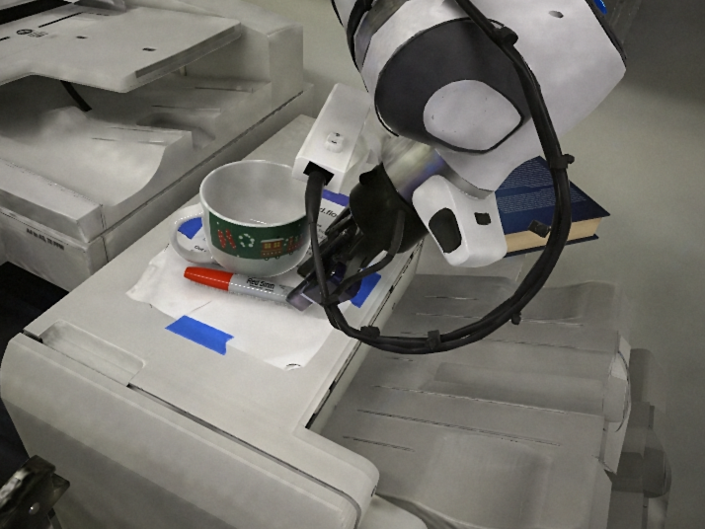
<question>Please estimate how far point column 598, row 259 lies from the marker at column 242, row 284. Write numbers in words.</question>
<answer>Seven hundred twenty-eight millimetres</answer>
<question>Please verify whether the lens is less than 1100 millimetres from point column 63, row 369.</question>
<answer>Yes</answer>
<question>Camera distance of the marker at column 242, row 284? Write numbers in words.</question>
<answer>Five hundred eighty-eight millimetres</answer>
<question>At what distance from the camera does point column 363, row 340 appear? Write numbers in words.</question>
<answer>Three hundred fifty millimetres</answer>
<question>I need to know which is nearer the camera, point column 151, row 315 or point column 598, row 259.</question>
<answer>Point column 151, row 315</answer>
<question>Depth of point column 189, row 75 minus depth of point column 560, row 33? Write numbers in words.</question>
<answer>Five hundred forty-seven millimetres</answer>
